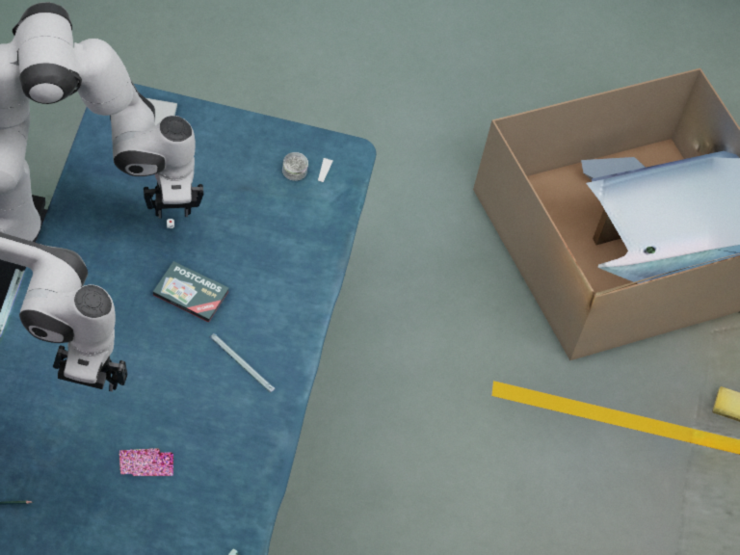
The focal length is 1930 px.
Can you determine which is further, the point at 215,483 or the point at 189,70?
the point at 189,70

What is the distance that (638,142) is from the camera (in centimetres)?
564.0

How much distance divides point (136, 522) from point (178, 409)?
0.287 m

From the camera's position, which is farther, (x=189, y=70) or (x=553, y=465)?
(x=189, y=70)

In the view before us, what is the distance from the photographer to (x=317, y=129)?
15.412 ft

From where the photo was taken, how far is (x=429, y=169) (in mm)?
5554

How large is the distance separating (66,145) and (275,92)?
24.81 inches

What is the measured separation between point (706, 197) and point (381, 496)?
3.968ft

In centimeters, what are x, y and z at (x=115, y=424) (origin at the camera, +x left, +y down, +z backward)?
(55.8, 32.1, -422.8)

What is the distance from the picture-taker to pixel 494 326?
5304mm

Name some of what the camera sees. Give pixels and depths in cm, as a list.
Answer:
- long thin tube [270,386]: 431.0 cm
- dark box [203,292]: 440.6 cm

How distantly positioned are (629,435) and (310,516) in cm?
89.6

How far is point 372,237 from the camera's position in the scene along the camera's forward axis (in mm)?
5412

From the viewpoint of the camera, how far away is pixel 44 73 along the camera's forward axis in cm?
382.8

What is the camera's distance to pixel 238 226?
14.856 ft

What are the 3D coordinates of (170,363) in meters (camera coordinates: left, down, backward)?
(0.447, 0.193, -4.321)

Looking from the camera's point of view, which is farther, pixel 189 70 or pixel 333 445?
pixel 189 70

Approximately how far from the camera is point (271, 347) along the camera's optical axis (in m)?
4.370
